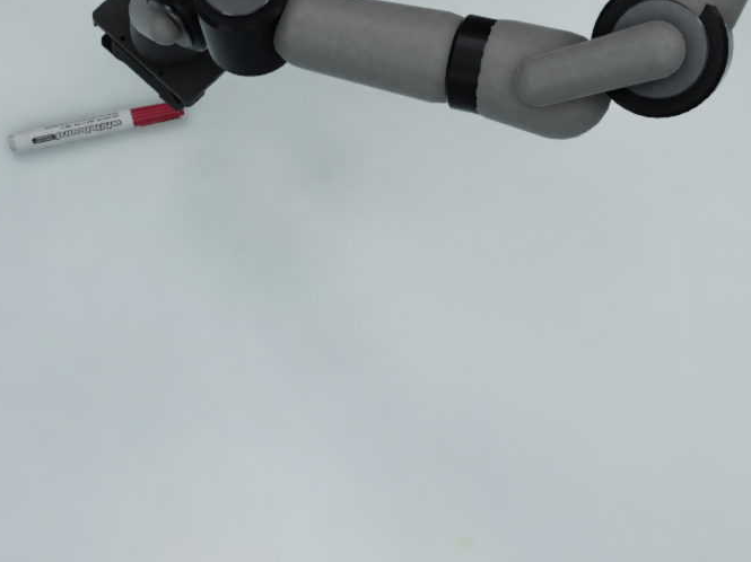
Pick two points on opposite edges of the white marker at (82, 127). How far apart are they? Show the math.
Real size: about 10.4 cm
Opposite edges: (9, 143), (131, 117)
Apparent size = sqrt((131 - 9)^2 + (143 - 117)^2) = 125 px
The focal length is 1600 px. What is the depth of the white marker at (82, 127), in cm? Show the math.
Depth = focal length * real size / apparent size = 1600 * 10.4 / 125 = 133.1 cm
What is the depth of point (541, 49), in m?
1.028
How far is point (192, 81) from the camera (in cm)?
121.4
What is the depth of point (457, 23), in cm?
104.9
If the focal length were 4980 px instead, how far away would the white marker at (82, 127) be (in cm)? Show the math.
Depth = focal length * real size / apparent size = 4980 * 10.4 / 125 = 414.3 cm
